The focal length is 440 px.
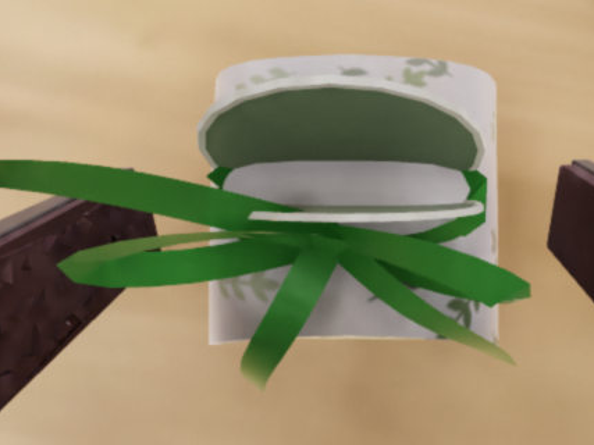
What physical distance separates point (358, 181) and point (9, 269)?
50 mm

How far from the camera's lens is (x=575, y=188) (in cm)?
7.7

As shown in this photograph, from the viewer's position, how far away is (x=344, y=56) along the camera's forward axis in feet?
0.274

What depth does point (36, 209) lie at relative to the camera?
0.259 feet

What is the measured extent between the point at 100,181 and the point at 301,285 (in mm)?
32

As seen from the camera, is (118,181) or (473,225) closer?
(118,181)

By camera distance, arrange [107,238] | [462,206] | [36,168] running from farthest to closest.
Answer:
[107,238] > [462,206] > [36,168]

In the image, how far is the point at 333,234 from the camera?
2.68 inches

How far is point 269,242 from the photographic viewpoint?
0.072 metres

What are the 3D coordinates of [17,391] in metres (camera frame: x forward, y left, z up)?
(0.067, 0.037, -0.024)

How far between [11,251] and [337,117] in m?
0.048

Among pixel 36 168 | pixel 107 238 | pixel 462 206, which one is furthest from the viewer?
pixel 107 238

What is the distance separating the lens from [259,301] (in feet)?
0.265

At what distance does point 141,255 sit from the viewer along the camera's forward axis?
7.0cm

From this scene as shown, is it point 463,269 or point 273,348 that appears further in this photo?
point 273,348

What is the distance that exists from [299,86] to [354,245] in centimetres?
2.5

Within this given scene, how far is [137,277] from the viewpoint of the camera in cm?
7.2

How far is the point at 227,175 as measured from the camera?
7.9cm

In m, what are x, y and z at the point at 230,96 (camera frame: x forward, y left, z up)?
(0.059, 0.008, 0.016)

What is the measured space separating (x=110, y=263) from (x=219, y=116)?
2.7 cm

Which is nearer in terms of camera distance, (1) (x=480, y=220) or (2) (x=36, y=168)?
(2) (x=36, y=168)

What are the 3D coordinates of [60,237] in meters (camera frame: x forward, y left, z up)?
(0.077, 0.036, -0.003)
